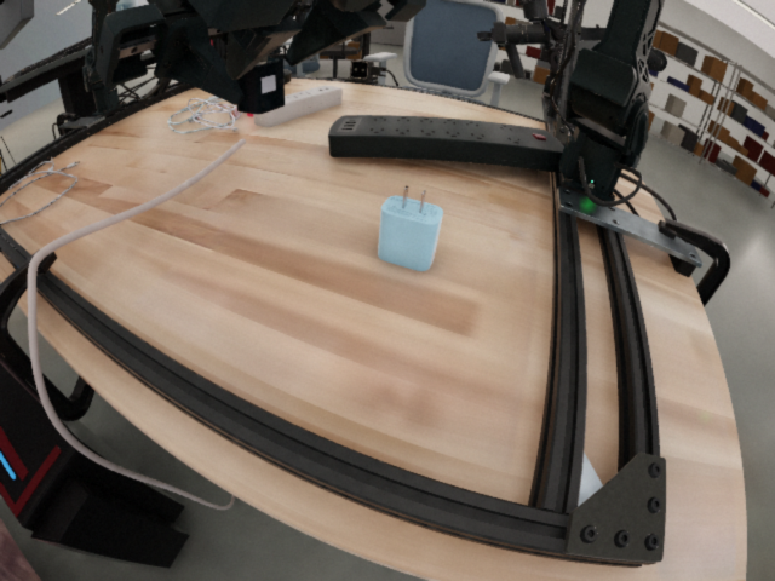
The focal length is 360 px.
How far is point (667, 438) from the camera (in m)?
0.171
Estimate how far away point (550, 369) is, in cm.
20.3
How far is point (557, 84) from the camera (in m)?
0.556
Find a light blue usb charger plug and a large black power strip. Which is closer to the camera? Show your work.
Light blue usb charger plug: at (418, 226), depth ≈ 24.0 cm
Large black power strip: at (492, 151), depth ≈ 37.6 cm
Compare the depths: 24.0 < 37.6
Answer: light blue usb charger plug
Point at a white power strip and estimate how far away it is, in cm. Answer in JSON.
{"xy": [305, 107], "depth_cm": 51.1}
